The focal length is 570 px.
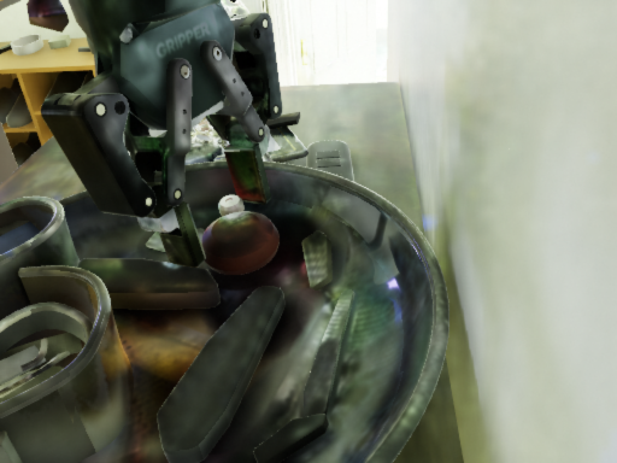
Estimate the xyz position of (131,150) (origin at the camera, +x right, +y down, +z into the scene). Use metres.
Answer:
(-0.085, -0.039, 0.274)

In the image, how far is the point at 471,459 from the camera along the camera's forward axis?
0.216m

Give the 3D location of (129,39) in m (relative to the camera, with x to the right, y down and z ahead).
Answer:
(-0.075, -0.081, 0.239)

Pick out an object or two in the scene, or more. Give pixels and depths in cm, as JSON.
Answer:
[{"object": "pale green chunk", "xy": [318, 248], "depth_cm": 32.1}, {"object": "white ring", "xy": [35, 44], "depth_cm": 195.8}, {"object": "empty tape roll", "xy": [23, 326], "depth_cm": 27.7}, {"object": "reddish-brown rounded ball", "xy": [245, 250], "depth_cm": 31.2}, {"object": "long thin strip", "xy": [315, 397], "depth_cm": 24.7}]

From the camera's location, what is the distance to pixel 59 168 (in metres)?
0.496

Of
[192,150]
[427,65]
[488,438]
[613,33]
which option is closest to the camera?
[613,33]

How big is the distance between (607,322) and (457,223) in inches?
5.96

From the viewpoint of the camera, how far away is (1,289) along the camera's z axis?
0.293m

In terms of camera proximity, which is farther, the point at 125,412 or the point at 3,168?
the point at 3,168

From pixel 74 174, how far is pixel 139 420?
0.294m

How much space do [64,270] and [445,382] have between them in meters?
0.195

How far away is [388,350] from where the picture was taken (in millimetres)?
256

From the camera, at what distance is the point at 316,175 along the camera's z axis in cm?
34.3

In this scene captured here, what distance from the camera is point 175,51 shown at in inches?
10.27

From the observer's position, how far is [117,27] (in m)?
0.233

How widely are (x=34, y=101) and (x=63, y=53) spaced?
192 millimetres

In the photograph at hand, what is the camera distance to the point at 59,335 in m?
0.286

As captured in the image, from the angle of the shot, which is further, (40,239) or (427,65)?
(427,65)
